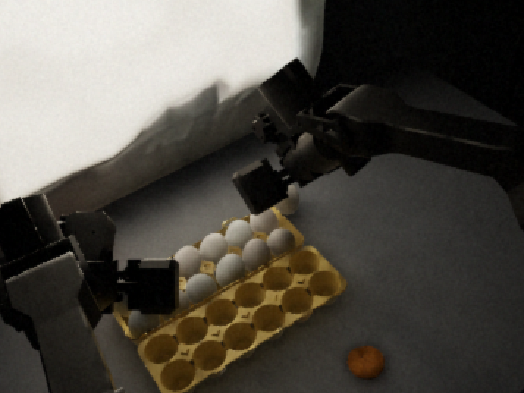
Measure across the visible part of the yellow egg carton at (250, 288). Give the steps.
True span ~ 26.7 cm
Opposite edges: (142, 361), (313, 247)
Span in the image = sqrt((313 - 142)**2 + (361 - 247)**2) = 206 px
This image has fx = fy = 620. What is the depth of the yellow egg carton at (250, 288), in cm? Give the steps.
Depth = focal length * true span / span in the image = 620 * 26.7 / 206 = 80.4 cm
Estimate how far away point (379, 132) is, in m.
0.633
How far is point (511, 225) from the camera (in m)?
0.899
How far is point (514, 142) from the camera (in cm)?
53.7
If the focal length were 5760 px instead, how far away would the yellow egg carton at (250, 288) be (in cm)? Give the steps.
Depth = focal length * true span / span in the image = 5760 * 26.7 / 206 = 746.6 cm
